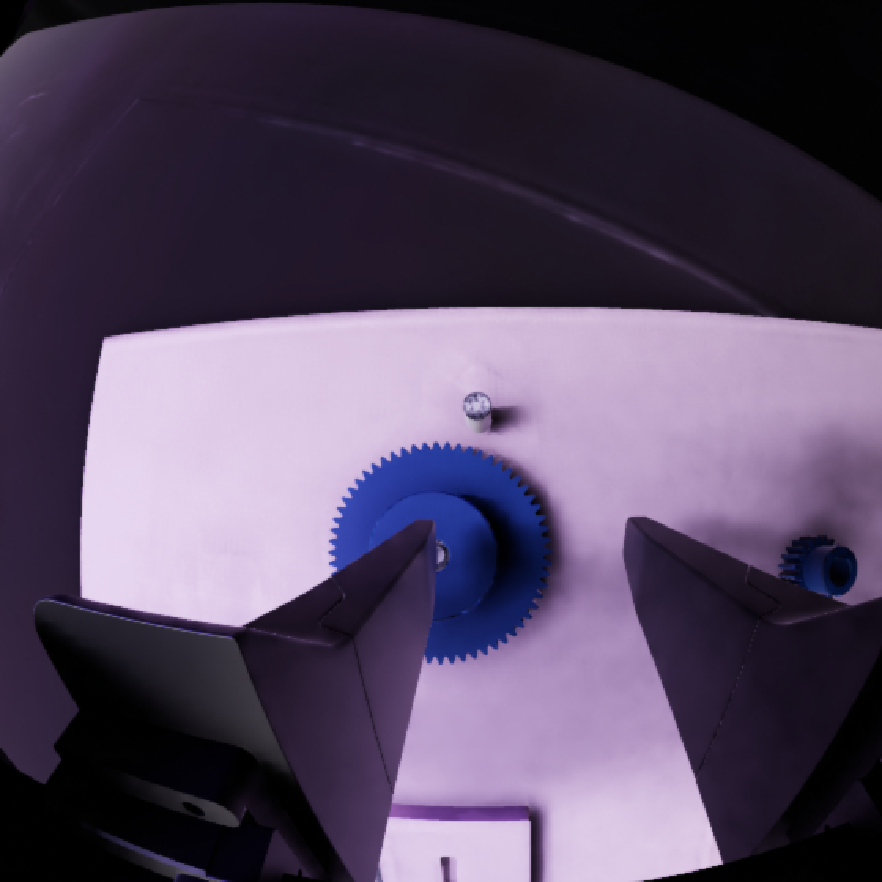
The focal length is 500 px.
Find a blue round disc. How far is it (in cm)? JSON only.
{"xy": [476, 531], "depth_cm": 12.3}
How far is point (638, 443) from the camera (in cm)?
15.0
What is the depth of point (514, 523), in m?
0.134
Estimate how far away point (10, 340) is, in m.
0.161
